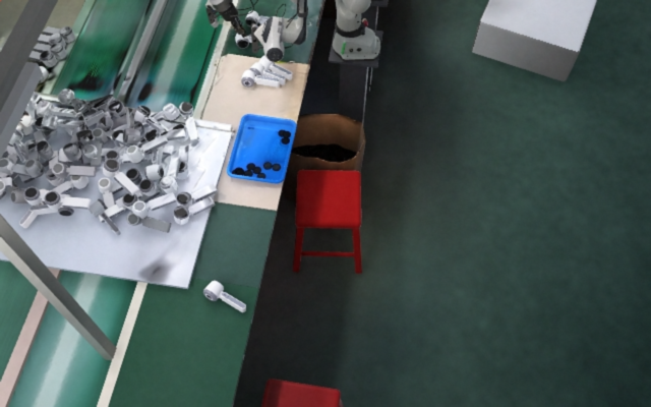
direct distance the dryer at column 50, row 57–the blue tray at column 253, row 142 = 1.0 m
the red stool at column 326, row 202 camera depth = 3.0 m
